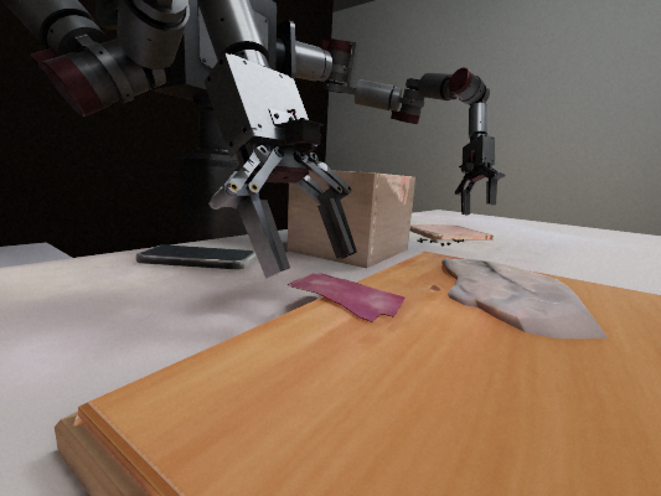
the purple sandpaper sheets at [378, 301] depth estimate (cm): 26.7
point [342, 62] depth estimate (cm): 111.1
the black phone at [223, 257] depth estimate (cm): 43.5
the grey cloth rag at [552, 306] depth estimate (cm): 24.4
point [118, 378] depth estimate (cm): 20.1
